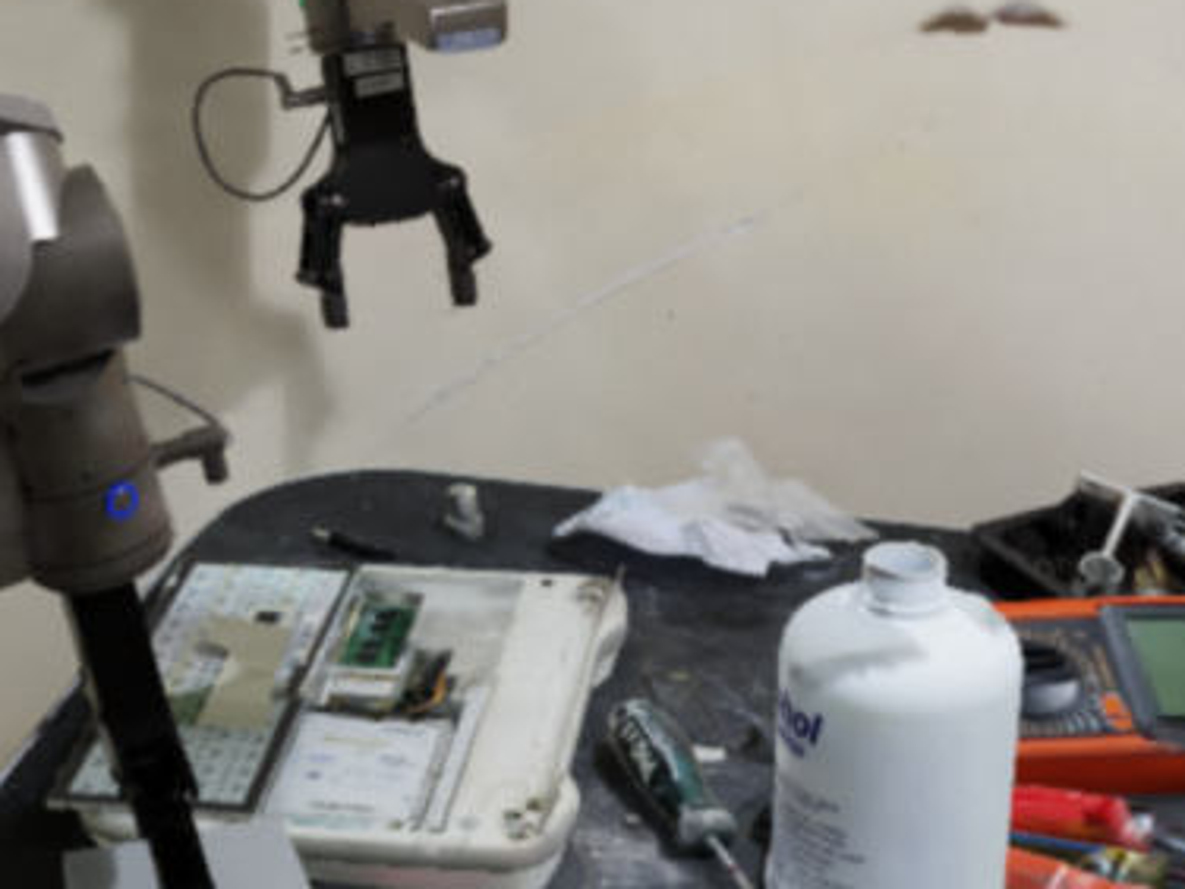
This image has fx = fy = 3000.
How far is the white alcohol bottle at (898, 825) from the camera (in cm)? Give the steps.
Actual size ~ 8.7 cm
Opposite edges: (772, 820), (1008, 831)
Size in the image = sqrt((1008 - 772)**2 + (831 - 820)**2) = 236 px
Distance from the camera = focal length * actual size / size in the image = 3000 * 8.7 / 236 = 110.6 cm
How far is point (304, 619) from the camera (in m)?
1.483
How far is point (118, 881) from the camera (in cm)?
117.5
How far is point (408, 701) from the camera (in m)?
1.435
